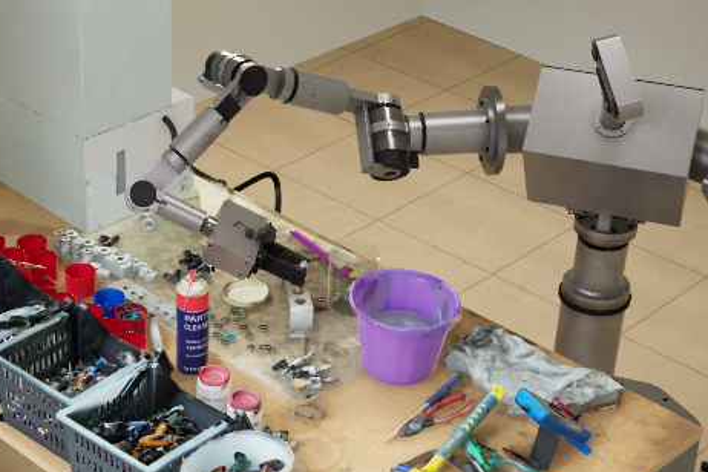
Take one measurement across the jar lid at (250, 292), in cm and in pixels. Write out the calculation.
Actual size ≈ 8.1 cm
Edge pixels: (222, 292), (268, 292)
Size in the image = 268 - 222 = 46 px
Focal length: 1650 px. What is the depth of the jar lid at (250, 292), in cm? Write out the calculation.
Depth = focal length × actual size / size in the image = 1650 × 8.1 / 46 = 290.5 cm
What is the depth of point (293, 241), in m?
3.06
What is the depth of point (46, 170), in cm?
310.6
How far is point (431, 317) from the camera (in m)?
2.73
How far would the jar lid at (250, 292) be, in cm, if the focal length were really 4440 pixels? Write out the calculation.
Depth = focal length × actual size / size in the image = 4440 × 8.1 / 46 = 781.8 cm
